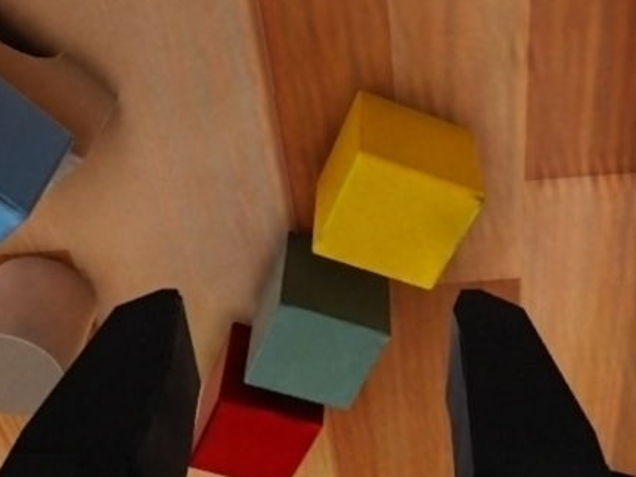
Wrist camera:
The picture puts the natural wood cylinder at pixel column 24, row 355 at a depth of 20 cm.
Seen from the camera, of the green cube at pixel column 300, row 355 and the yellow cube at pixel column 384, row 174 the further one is the green cube.
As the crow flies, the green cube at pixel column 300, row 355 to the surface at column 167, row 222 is 5 cm.
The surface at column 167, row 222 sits 21 cm from the camera.
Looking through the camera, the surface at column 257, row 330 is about 21 cm away.
